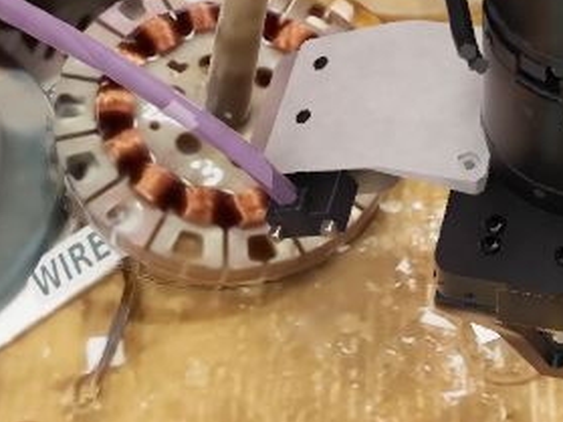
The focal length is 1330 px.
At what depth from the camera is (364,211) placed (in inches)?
19.10

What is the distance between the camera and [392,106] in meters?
0.363

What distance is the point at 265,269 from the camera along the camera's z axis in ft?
1.566

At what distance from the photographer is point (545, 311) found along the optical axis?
0.336 m

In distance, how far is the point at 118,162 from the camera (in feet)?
1.579

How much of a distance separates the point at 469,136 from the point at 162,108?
0.264 feet

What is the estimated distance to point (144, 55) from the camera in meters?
0.504

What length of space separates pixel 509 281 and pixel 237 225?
0.166 meters

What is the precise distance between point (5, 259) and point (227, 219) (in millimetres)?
91

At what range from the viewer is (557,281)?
32.9cm

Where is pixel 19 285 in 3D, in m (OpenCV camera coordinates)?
(-0.098, 0.028, 0.504)

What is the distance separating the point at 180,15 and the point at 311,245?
0.106 meters

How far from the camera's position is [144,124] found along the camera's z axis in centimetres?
49.3

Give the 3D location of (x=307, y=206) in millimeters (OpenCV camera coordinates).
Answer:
(7, -1, 370)

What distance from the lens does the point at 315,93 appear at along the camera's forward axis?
0.384m

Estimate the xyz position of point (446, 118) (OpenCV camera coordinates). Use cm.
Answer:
(4.4, -2.5, 35.5)
